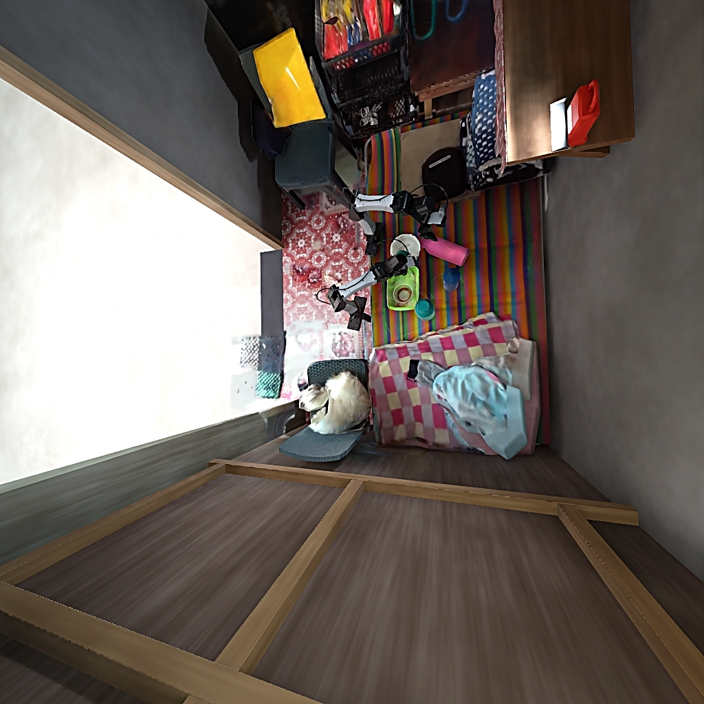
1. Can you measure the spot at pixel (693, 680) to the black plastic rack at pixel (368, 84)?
2.32 metres
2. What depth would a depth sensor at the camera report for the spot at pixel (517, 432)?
1.34 metres
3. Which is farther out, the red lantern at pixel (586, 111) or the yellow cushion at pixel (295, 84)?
the yellow cushion
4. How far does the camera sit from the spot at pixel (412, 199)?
1.24 metres
